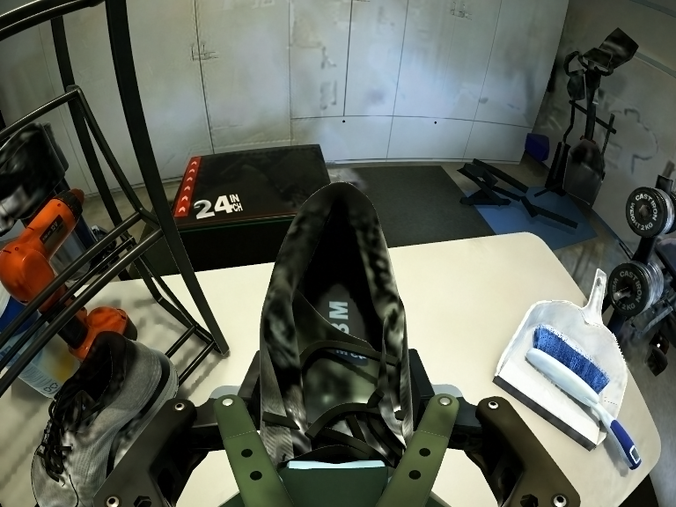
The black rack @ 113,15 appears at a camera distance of 11 centimeters.
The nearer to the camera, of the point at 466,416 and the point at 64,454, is the point at 466,416.
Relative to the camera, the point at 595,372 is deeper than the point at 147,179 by 15 centimeters.
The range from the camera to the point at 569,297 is 51 centimeters.
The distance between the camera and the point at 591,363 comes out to 36 centimeters.
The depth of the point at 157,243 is 173 centimeters.
